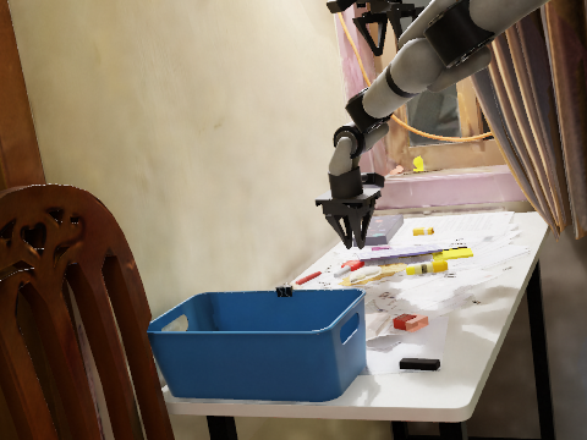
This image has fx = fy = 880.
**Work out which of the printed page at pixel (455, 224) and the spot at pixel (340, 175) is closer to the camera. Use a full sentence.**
Comparing how far the printed page at pixel (455, 224) and the spot at pixel (340, 175) are from the camera, the nearer is the spot at pixel (340, 175).

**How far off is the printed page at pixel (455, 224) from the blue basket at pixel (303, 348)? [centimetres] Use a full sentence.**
The actual distance between the blue basket at pixel (303, 348) and the printed page at pixel (455, 224) is close to 89 centimeters.

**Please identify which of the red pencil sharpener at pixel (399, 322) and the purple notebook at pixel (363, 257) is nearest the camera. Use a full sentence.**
Weighing the red pencil sharpener at pixel (399, 322) against the purple notebook at pixel (363, 257) for camera distance, the nearer is the red pencil sharpener.

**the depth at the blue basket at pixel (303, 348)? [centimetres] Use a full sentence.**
From the viewpoint of this photo, the blue basket at pixel (303, 348) is 107 centimeters away.

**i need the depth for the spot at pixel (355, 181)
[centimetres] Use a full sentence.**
From the viewpoint of this photo, the spot at pixel (355, 181) is 151 centimeters away.

